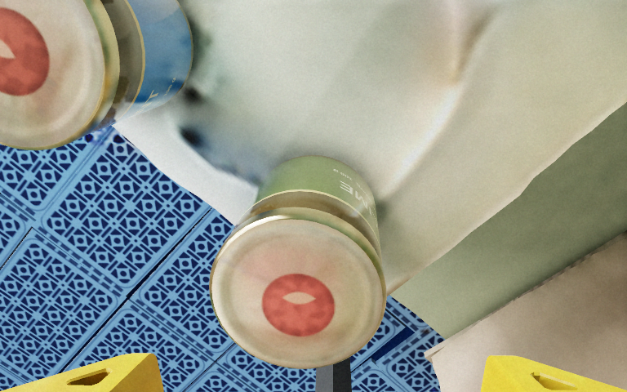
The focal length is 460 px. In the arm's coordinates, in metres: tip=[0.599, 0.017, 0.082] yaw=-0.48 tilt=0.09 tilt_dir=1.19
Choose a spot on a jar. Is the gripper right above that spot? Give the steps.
Jar: pixel (326, 308)
Where the gripper would land: (320, 284)
Error right in the picture: about 0.001 m
Error up in the picture: about -0.008 m
Picture right, in the arm's axes = (cos(yaw), sin(yaw)) = (cos(-0.48), sin(-0.48)) = (0.887, -0.462)
Picture up, in the arm's axes = (-sin(yaw), cos(yaw)) = (0.462, 0.887)
Move = error right * picture right + error up * picture up = 0.001 * (0.887, -0.462) + (-0.008) * (0.462, 0.887) = (-0.003, -0.008) m
New position = tip + move = (0.599, 0.017) + (-0.003, -0.008) = (0.596, 0.009) m
Distance to move = sqrt((-0.003)^2 + (-0.008)^2) = 0.009 m
Lined up (within 0.02 m)? 0.009 < 0.02, so yes
